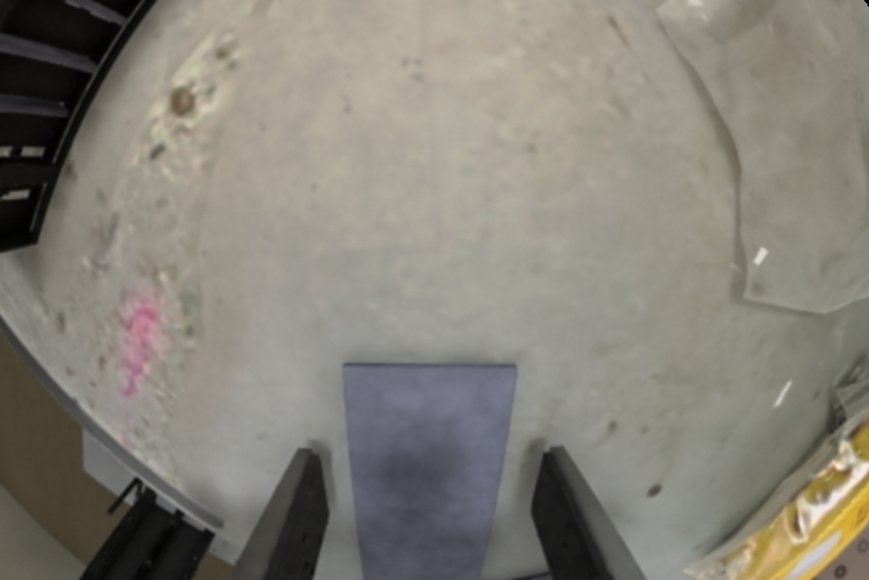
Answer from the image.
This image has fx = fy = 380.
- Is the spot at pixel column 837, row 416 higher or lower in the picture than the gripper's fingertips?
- higher
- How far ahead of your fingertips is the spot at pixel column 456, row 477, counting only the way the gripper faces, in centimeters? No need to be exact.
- approx. 1 centimeter
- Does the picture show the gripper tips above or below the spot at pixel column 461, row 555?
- above
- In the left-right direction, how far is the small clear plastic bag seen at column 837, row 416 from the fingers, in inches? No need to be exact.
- right by 9 inches
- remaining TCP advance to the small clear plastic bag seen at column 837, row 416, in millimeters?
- approx. 8 millimeters
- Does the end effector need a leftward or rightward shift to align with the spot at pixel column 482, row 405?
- right
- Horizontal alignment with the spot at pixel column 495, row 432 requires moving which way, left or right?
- right
